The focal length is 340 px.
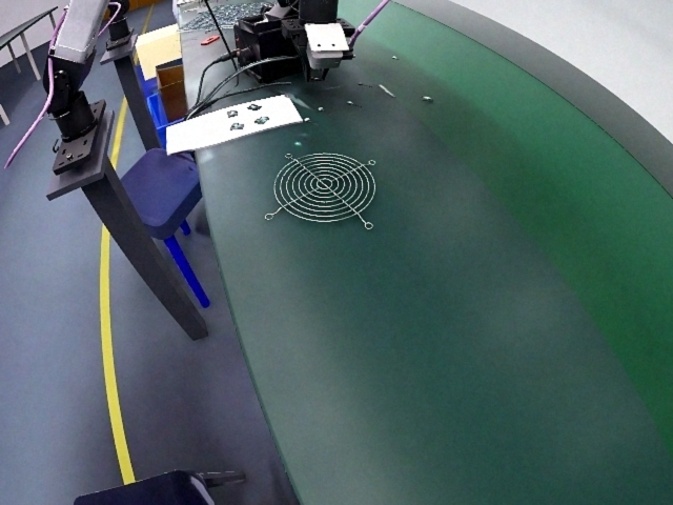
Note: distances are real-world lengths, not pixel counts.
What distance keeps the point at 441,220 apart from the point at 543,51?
945mm

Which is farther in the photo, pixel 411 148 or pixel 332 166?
pixel 411 148

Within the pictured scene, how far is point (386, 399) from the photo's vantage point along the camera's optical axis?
248 mm

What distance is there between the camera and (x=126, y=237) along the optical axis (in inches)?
23.96

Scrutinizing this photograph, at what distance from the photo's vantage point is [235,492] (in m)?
0.754

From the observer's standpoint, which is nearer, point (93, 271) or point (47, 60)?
point (47, 60)

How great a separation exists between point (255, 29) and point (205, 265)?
2.994 feet

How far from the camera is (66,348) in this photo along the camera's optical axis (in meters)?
0.959

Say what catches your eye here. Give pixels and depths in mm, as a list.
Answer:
- white paper sheet (191,135): 445 mm

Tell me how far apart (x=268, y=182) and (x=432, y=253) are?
201mm

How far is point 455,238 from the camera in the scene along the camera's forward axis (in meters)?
0.346

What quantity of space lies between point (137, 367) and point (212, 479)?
57.6 centimetres

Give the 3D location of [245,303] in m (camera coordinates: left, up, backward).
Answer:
(0.081, -0.045, -0.295)

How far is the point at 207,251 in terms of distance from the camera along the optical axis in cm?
123.8

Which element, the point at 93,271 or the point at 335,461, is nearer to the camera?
the point at 335,461

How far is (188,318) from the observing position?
0.917 metres

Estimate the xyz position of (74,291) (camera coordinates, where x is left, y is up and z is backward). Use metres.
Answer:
(1.065, -0.160, -1.101)

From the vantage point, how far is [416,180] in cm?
39.7
